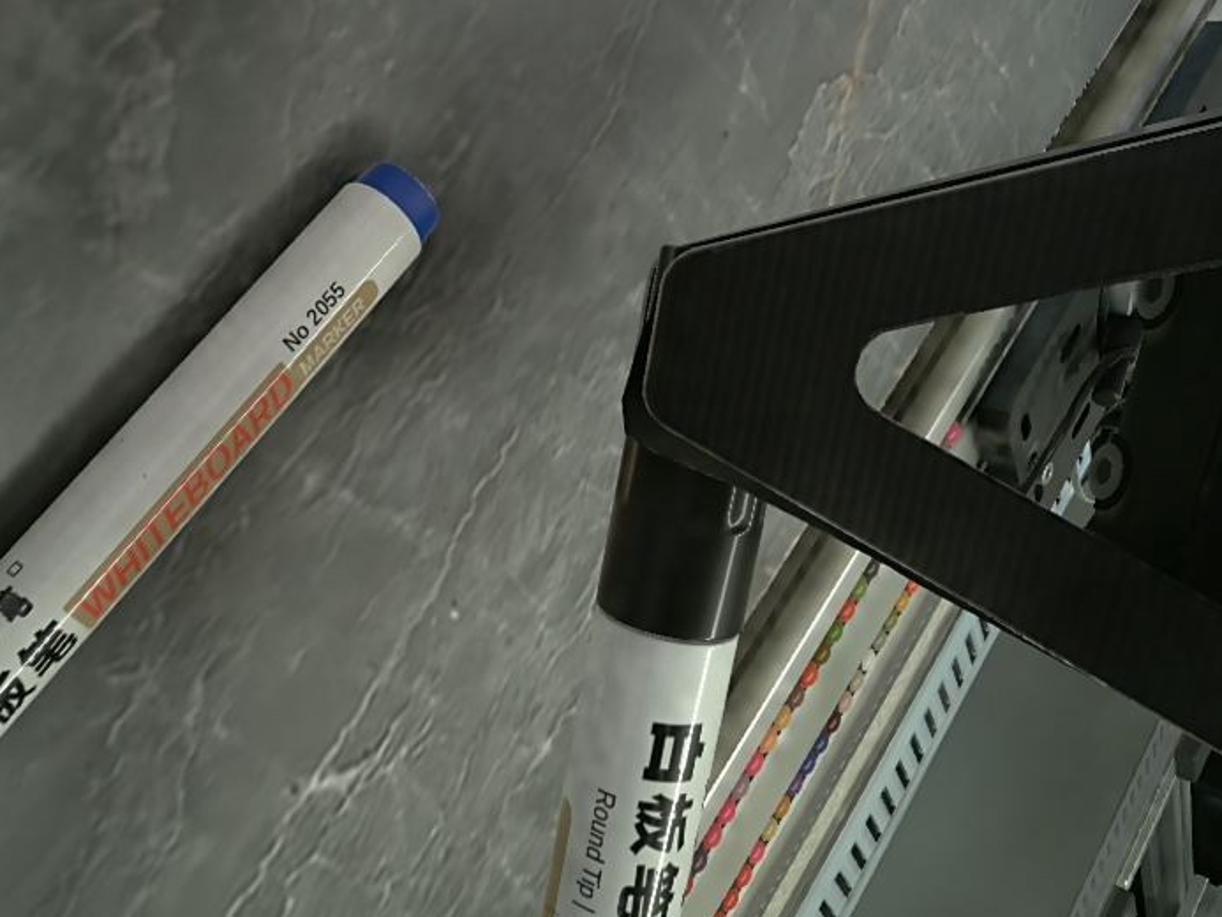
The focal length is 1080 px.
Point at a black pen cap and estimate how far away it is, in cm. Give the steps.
Location: (669, 568)
Opposite edges: (666, 636), (696, 471)
Size in the image = √((696 - 666)² + (636 - 471)²) = 168 px
Real size ≈ 1.5 cm
Depth = focal length × real size / size in the image = 1080 × 1.5 / 168 = 9.6 cm
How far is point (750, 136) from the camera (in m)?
0.221
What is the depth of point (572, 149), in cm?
18.6
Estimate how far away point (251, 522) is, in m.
0.160
